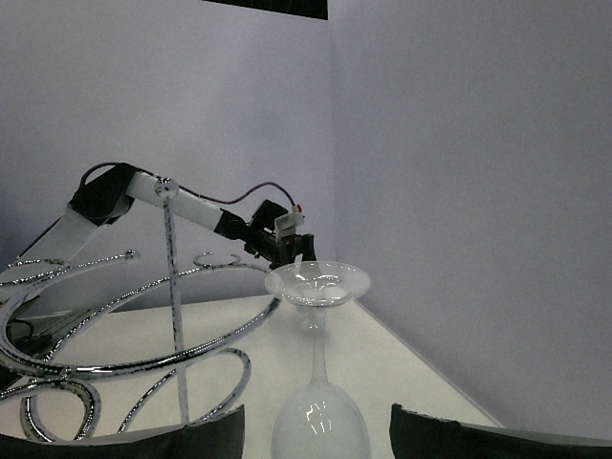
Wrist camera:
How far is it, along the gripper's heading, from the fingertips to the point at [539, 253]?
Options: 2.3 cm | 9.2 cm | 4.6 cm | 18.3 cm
18.3 cm
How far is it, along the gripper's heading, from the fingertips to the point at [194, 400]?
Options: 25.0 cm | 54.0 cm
25.0 cm
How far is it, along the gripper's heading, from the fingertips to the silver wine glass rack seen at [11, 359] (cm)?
0.9 cm
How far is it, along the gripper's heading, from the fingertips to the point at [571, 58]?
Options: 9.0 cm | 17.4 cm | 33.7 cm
17.4 cm
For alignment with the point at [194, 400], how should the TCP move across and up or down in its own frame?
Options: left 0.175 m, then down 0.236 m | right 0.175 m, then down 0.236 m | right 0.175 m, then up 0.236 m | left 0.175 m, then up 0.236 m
left 0.175 m, then down 0.236 m
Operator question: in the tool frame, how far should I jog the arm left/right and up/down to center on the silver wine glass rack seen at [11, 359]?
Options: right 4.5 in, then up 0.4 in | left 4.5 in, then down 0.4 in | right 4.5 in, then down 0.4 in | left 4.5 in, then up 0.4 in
left 4.5 in, then up 0.4 in
